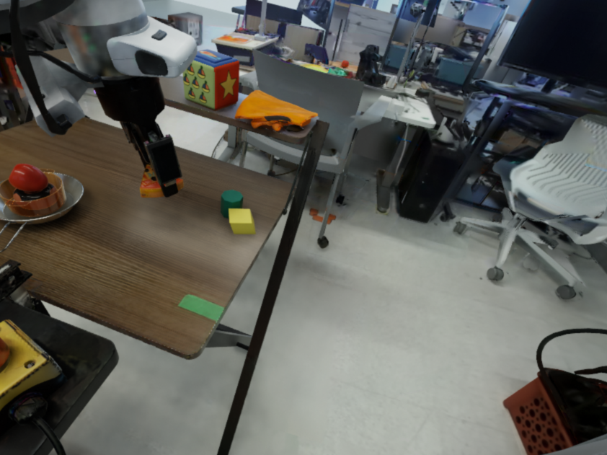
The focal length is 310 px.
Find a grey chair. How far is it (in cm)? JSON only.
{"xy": [292, 79], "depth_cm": 118.0}
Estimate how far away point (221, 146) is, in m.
2.253
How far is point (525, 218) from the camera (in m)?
1.495
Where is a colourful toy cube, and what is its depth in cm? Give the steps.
Location: (215, 76)
Edge pixels: (203, 106), (221, 53)
Size in the image = √((221 − 203)² + (106 − 53)²) = 56 px
True size ≈ 10.3 cm
Depth = focal length × true size ÷ size in the image = 310 × 10.3 ÷ 56 = 57.0 cm
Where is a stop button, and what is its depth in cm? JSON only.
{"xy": [4, 381], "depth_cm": 27.8}
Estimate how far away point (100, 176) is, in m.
0.614
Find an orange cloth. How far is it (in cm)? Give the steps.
Location: (281, 112)
Edge pixels: (241, 103), (301, 127)
Size in the image = √((301 − 241)² + (127 − 103)²) = 65 px
True size ≈ 13.0 cm
Depth = focal length × true size ÷ size in the image = 310 × 13.0 ÷ 65 = 62.0 cm
